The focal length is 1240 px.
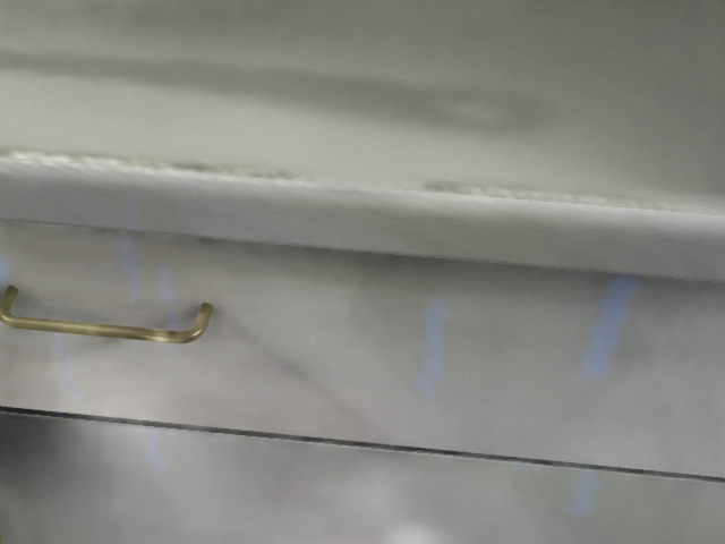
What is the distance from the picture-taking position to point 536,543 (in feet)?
2.408

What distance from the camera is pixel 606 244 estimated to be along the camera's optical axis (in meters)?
0.530

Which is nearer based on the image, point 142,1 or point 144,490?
point 142,1

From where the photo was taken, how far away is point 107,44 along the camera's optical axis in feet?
1.966

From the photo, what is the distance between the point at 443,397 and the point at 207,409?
0.133m

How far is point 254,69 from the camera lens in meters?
0.584

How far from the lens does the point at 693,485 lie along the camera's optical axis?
26.76 inches

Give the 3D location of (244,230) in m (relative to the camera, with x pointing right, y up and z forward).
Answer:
(-0.053, 0.018, 0.552)

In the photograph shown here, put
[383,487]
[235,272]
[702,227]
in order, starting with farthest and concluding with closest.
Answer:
[383,487] → [235,272] → [702,227]

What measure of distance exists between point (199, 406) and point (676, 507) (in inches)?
10.74

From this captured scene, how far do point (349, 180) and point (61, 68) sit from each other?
159 mm

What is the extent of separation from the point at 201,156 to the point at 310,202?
52 mm

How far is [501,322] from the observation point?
608mm

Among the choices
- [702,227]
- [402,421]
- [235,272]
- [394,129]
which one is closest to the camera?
[702,227]

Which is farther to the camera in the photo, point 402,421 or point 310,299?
point 402,421

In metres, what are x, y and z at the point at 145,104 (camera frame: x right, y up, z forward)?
(-0.099, 0.076, 0.565)

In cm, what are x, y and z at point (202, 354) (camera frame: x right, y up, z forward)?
(-8.5, -4.3, 65.3)

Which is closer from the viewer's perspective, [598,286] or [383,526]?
[598,286]

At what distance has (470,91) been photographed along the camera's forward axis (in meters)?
0.572

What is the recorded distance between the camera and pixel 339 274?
0.599 metres

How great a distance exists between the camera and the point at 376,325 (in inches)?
24.44

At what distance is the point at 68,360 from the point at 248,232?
174 mm

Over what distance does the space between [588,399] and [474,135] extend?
0.170 m
